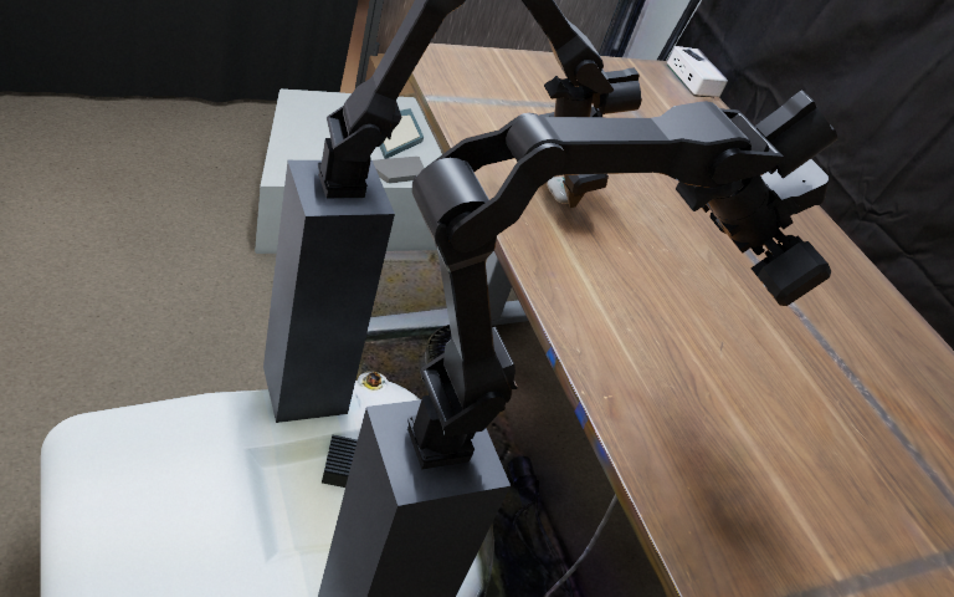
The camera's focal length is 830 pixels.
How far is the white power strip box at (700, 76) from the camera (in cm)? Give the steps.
Actual size: about 15.9 cm
Edge pixels: (673, 47), (718, 96)
Size in the image = sqrt((718 - 673)^2 + (96 - 47)^2) = 67 px
Distance = focal length * actual size / size in the image = 830 * 15.9 / 67 = 197.0 cm
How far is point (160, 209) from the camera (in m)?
2.446
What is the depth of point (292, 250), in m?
1.327
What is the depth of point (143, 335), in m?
2.100
